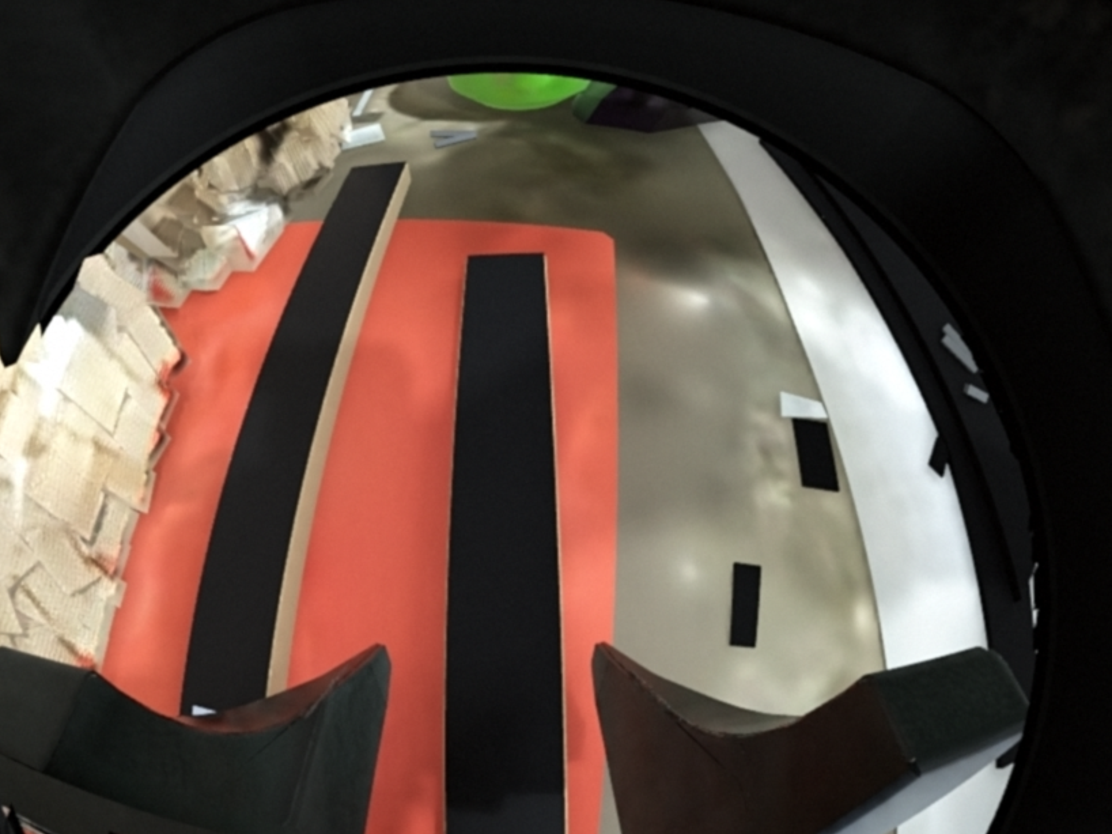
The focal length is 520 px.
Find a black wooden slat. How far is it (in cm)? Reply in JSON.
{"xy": [521, 747], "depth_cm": 15.4}
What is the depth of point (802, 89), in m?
0.013
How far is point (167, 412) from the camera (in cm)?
21.2
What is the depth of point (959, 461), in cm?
20.2
